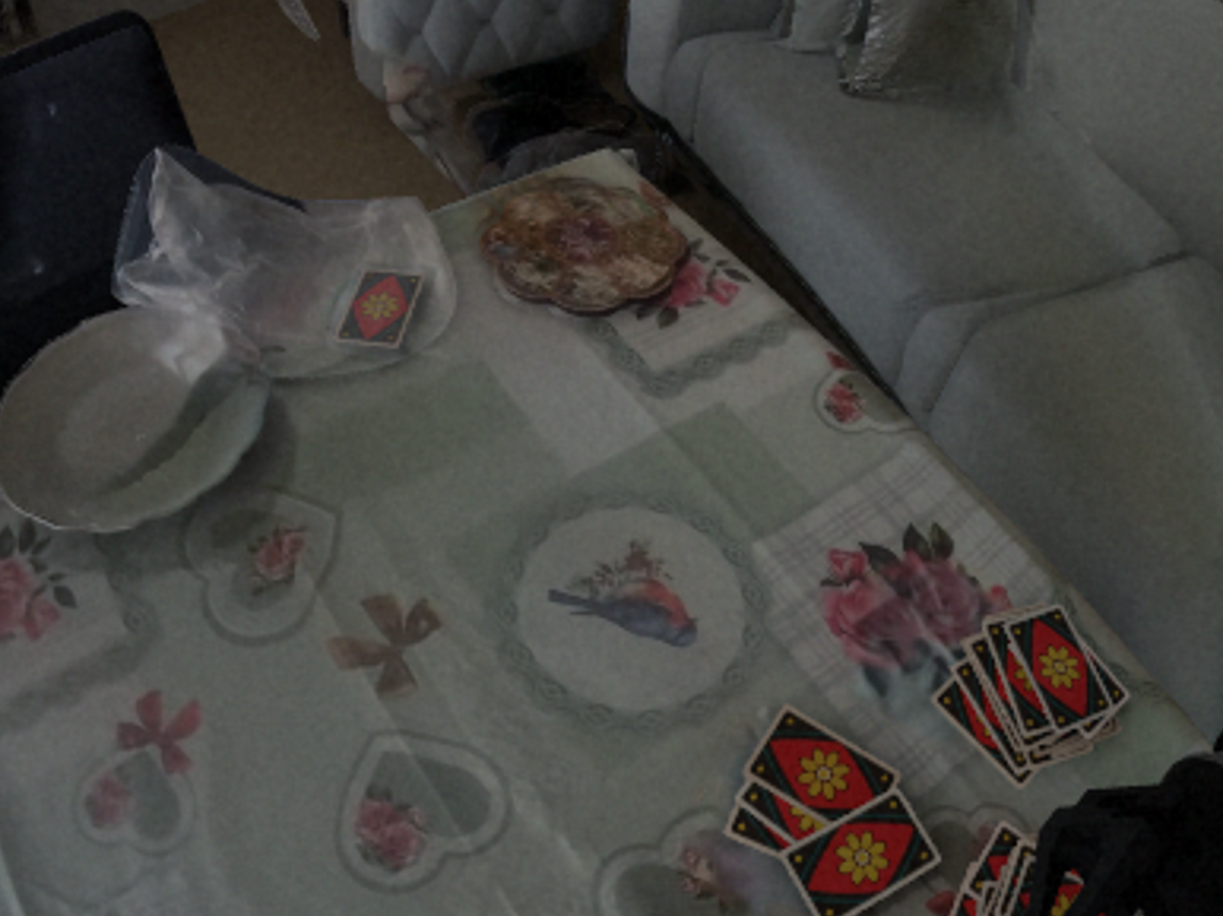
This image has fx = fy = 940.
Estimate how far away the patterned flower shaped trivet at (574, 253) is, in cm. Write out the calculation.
True size: about 17.7 cm
Edges: (481, 253), (689, 253)
Size in pixels = 689 - 481 = 208 px
Distance = focal length * true size / size in pixels = 940 * 17.7 / 208 = 80.0 cm
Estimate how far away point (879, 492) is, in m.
0.646
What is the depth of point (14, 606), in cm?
56.8
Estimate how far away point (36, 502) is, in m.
0.586
